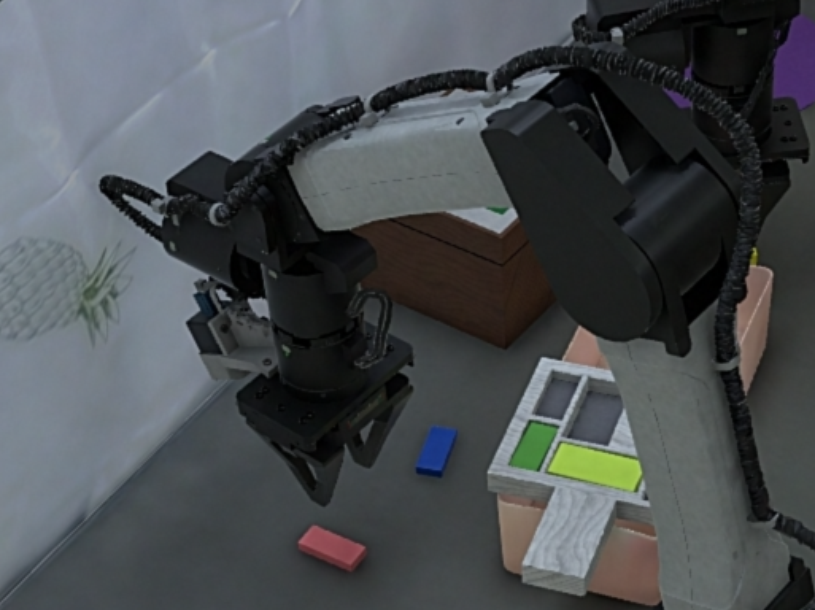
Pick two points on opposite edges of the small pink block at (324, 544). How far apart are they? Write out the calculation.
True size ≈ 4.4 cm
Opposite edges: (303, 536), (361, 560)
Size in pixels = √((361 - 303)² + (560 - 536)²) = 63 px
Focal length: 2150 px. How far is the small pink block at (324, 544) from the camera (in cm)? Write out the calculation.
Depth = focal length · true size / size in pixels = 2150 · 4.4 / 63 = 150.2 cm
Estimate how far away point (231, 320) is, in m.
1.383
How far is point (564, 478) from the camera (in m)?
1.371
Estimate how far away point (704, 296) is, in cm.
108.7
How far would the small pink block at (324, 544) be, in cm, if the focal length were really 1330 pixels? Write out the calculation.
Depth = focal length · true size / size in pixels = 1330 · 4.4 / 63 = 92.9 cm
